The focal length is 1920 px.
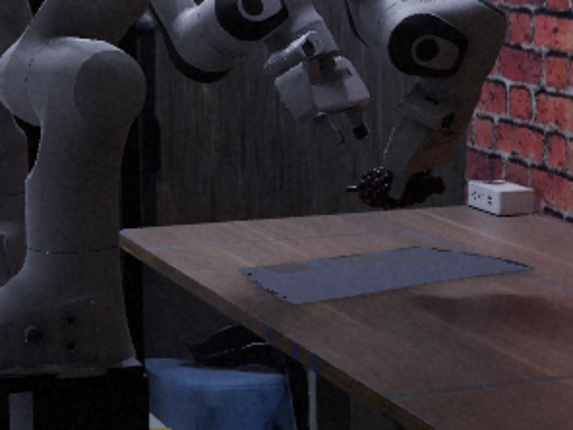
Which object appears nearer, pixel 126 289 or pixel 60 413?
pixel 60 413

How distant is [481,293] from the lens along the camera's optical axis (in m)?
2.74

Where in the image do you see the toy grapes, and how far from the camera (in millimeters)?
(421,186), 2671 millimeters

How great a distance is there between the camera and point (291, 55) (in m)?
2.63

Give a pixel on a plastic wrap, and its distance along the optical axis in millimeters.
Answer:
(335, 276), 2881 millimeters

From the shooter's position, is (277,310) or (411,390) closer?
(411,390)

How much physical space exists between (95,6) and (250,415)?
216.6 centimetres

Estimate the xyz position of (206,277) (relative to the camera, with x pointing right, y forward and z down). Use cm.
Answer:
(-12.1, 289.3, 9.4)

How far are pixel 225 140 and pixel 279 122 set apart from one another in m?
0.14

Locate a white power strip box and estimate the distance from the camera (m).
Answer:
[498, 196], 3.405 m

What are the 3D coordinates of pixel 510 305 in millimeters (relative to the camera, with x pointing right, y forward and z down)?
(309, 2657, 124)

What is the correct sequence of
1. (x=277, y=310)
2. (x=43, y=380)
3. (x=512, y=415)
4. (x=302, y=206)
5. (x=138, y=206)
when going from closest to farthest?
(x=512, y=415), (x=43, y=380), (x=277, y=310), (x=138, y=206), (x=302, y=206)

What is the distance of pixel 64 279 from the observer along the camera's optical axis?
7.417 ft

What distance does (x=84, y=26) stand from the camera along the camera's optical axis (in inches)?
90.29

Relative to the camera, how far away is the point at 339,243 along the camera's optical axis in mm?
3176

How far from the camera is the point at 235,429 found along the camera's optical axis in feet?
14.18

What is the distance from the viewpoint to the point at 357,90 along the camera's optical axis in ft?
9.06

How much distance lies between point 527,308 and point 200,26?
1.950ft

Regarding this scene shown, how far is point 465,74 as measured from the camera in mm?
2603

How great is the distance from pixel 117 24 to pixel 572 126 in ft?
4.03
